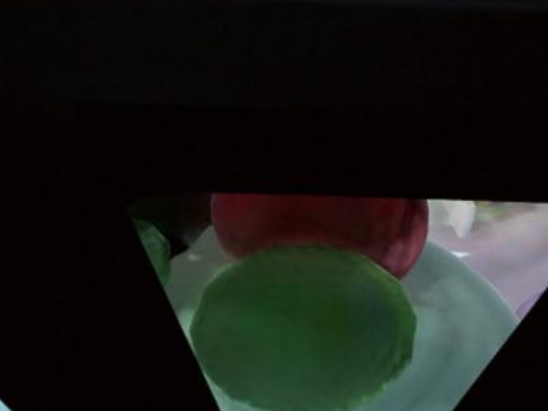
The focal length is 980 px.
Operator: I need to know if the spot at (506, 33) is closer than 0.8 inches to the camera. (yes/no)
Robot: No
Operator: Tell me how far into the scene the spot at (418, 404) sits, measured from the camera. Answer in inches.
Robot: Roughly 3.8 inches
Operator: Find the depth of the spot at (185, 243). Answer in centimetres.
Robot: Roughly 11.3 centimetres
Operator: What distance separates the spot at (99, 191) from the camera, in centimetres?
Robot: Roughly 4.5 centimetres
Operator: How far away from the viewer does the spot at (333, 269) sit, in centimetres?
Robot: Roughly 9.7 centimetres
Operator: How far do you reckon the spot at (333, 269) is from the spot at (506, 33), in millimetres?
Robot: Roughly 59 millimetres
